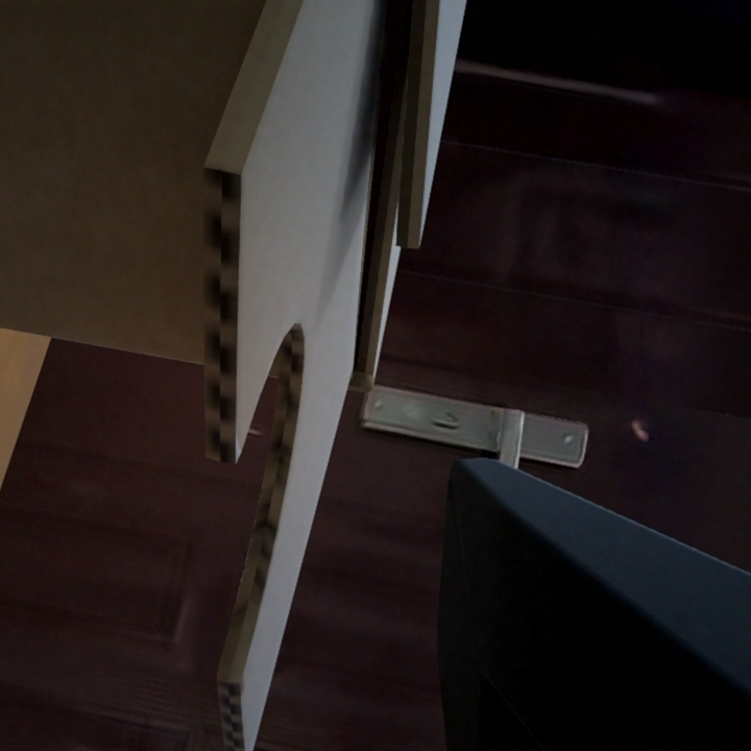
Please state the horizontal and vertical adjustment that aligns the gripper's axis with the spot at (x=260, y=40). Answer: Needs 0.3 inches right and 1.1 inches up to point at the spot at (x=260, y=40).
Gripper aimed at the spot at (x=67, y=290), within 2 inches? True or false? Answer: true
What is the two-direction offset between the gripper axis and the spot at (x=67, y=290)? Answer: To line the gripper up with the spot at (x=67, y=290) in its own frame, it should move 0.6 inches left and 1.1 inches down.
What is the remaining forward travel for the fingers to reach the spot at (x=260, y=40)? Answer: About 0.7 inches.
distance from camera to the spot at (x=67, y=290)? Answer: It's 7.9 inches away.
